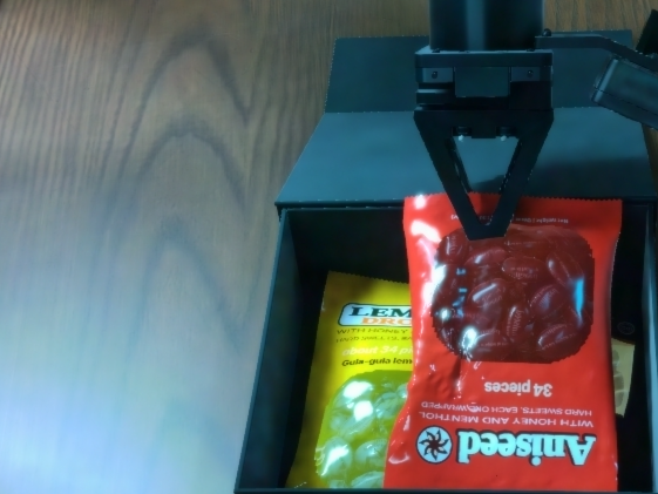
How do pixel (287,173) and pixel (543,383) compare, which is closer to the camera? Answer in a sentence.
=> That would be pixel (543,383).
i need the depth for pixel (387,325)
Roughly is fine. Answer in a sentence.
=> Its depth is about 77 centimeters.
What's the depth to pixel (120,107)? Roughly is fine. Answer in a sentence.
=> That's 97 centimeters.
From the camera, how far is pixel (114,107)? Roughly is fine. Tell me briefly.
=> Roughly 97 centimeters from the viewpoint.
